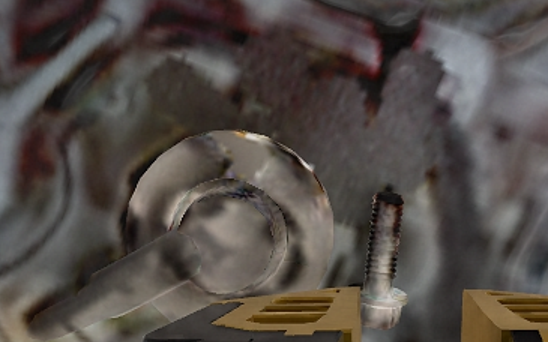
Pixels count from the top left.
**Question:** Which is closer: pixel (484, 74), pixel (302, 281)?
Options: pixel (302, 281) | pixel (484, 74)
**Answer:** pixel (484, 74)

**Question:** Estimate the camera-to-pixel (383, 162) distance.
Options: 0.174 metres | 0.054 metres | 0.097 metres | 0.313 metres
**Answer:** 0.174 metres

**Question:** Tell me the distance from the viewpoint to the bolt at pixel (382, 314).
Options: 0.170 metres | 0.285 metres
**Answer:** 0.170 metres

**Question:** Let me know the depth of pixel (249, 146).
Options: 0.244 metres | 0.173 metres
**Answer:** 0.173 metres

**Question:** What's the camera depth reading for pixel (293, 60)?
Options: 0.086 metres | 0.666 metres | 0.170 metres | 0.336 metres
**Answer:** 0.170 metres

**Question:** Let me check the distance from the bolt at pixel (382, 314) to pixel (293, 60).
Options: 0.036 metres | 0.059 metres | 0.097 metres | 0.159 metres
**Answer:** 0.059 metres

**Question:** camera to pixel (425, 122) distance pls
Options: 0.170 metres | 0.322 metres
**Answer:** 0.170 metres

